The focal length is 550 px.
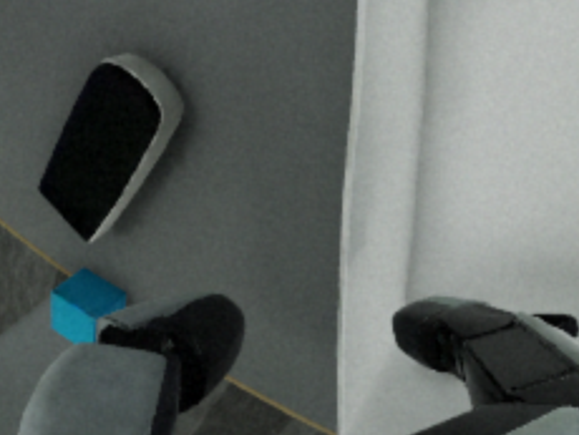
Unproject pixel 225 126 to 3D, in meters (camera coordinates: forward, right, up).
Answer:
(0.297, -0.035, 0.049)

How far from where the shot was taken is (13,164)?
1.228ft

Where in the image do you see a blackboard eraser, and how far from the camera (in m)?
(117,144), 0.292 m

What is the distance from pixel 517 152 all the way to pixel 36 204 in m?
0.326

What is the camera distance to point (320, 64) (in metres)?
0.263

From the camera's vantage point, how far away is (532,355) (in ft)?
0.348

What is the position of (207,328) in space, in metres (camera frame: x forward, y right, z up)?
(0.143, -0.021, -0.030)

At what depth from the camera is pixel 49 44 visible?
1.037ft

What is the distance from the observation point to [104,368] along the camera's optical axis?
0.346 feet

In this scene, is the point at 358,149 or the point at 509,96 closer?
the point at 358,149

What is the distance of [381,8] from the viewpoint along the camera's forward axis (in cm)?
16.9

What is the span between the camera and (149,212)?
0.343m

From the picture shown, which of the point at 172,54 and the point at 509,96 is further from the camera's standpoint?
the point at 172,54

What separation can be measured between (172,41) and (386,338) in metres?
0.195

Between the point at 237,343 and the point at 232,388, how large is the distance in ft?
4.926

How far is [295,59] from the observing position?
26.6cm

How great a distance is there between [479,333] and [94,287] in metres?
0.307
